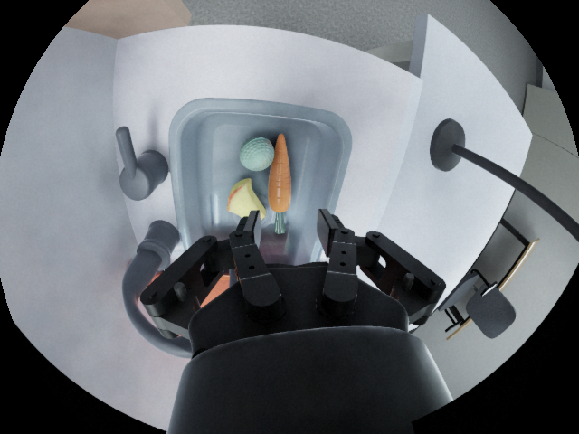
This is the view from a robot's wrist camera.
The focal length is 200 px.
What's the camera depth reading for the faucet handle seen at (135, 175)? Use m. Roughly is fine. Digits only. 0.13
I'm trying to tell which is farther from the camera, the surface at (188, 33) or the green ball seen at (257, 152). green ball seen at (257, 152)
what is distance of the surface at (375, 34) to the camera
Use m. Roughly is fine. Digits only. 0.64
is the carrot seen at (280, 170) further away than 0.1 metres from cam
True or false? true
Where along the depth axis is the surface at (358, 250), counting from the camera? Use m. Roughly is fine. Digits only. 0.11
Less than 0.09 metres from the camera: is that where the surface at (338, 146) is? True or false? false
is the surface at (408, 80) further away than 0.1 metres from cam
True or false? true
